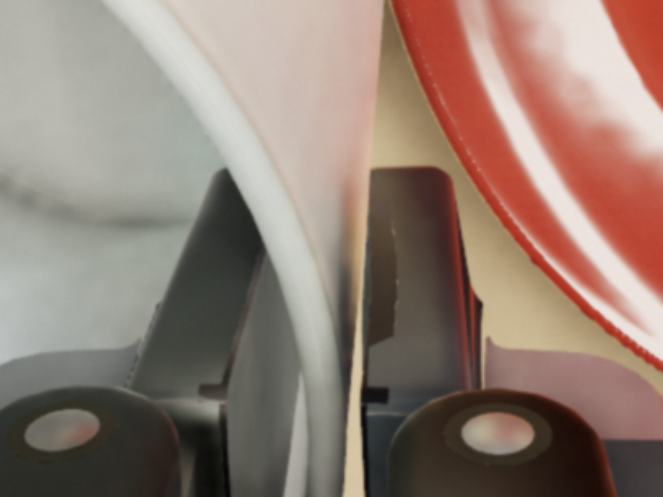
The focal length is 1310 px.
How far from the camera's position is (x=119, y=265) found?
20.5cm

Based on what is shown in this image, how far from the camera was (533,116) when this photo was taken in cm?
23.4

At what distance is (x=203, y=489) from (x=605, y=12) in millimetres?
167

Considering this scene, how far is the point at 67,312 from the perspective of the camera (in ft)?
0.636

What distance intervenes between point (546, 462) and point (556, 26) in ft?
0.560

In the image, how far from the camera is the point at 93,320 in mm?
192

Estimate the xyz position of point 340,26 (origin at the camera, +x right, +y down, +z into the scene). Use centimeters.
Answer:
(0.1, -2.2, 13.0)

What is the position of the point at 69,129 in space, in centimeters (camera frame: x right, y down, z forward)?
(-4.2, -1.9, 21.1)

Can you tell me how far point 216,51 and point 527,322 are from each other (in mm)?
200

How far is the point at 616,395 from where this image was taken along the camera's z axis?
0.272 ft

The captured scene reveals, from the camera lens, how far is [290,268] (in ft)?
0.289

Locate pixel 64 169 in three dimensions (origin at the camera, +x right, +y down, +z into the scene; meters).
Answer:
(-0.043, -0.013, 0.215)

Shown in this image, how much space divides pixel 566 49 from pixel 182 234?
0.249 ft

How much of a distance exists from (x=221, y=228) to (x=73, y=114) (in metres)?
0.117

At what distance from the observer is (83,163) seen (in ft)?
0.701

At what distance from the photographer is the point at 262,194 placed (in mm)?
86

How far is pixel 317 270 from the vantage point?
8.9 cm
